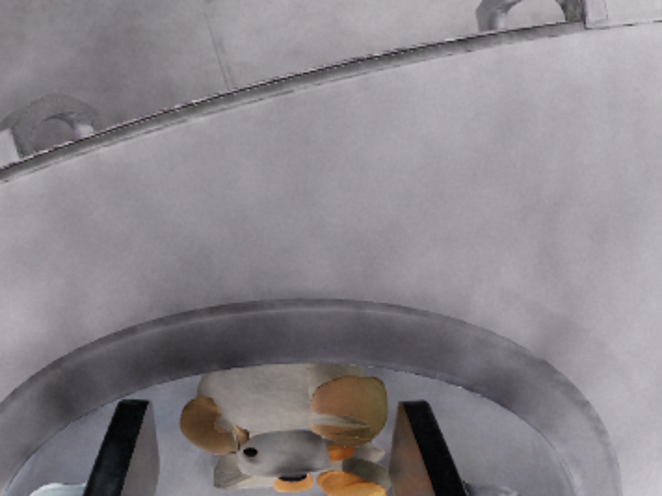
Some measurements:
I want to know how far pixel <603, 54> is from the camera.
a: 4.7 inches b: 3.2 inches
b

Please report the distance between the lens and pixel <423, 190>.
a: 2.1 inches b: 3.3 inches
b

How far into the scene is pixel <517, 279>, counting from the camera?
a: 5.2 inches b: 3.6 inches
b

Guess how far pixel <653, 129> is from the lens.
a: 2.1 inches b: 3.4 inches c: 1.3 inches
b

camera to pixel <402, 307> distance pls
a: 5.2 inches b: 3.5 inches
b

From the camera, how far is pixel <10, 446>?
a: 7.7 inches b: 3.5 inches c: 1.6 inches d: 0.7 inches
b

